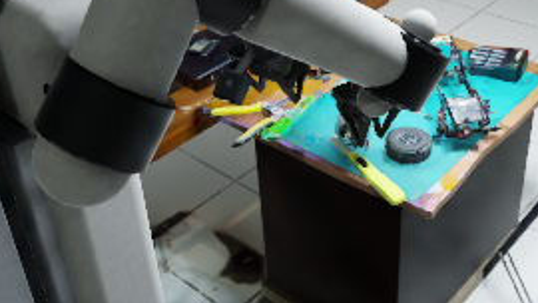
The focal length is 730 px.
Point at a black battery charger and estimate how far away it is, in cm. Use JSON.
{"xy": [487, 58], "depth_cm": 140.3}
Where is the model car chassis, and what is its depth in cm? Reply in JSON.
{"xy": [481, 112], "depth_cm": 118.1}
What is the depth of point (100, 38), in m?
0.543
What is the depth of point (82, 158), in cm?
54.1
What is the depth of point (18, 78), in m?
0.620
